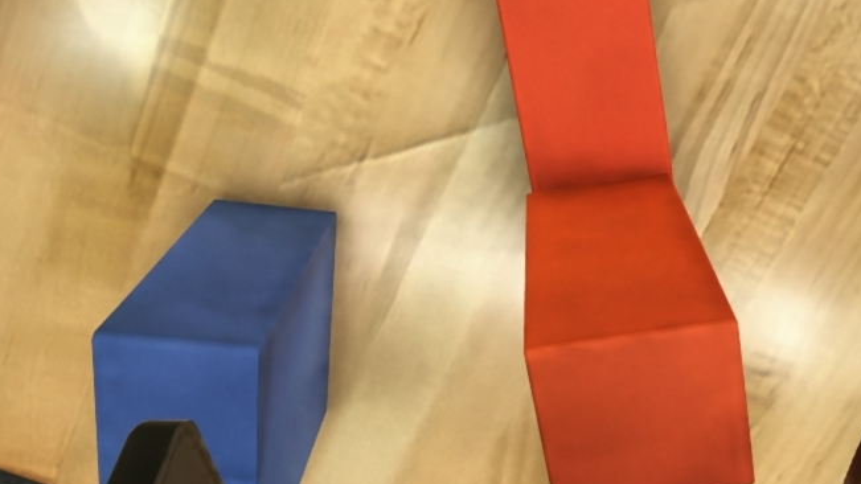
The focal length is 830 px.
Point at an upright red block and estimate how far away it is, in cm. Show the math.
Pixel: (642, 291)
Edges: (523, 355), (737, 324)
Apparent size = sqrt((737 - 523)**2 + (355 - 324)**2) = 216 px
Real size ~ 3.7 cm
Distance = focal length * real size / apparent size = 830 * 3.7 / 216 = 14.2 cm
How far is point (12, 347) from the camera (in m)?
0.27
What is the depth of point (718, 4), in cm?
23.9
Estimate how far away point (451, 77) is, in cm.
24.4
